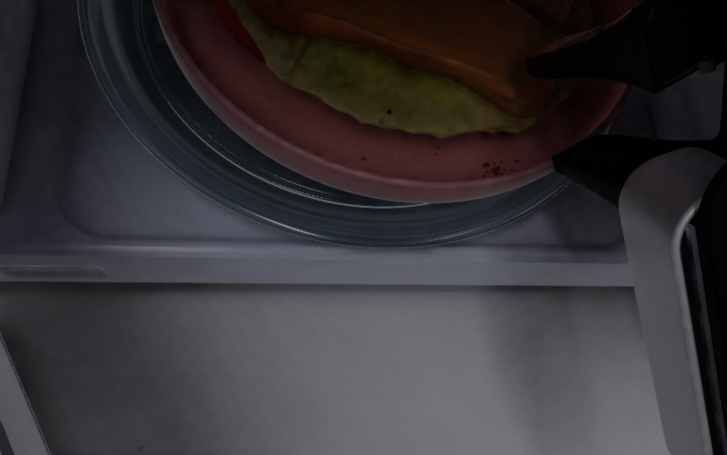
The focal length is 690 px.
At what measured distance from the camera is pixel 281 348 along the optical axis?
29.9 cm

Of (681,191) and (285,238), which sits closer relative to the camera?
(681,191)

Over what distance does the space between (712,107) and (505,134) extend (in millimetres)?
86

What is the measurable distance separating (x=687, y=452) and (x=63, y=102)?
250mm

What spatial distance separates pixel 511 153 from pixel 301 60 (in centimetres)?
9.5

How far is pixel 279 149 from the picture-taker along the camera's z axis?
242 millimetres

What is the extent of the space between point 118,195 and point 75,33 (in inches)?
3.07

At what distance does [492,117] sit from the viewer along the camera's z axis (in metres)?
0.27

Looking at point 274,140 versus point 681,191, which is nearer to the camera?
point 681,191

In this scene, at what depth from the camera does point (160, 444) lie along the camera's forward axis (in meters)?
0.28

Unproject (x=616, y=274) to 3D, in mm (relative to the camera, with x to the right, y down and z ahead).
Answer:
(112, 21, 305)

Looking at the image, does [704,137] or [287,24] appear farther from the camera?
[704,137]

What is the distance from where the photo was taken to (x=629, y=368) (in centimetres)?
32.3

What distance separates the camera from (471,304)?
0.32 metres

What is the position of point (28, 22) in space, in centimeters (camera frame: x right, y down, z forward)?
(-13.6, -8.4, 28.1)

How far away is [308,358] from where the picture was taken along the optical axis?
29.9 cm

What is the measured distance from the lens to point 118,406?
27.9 centimetres
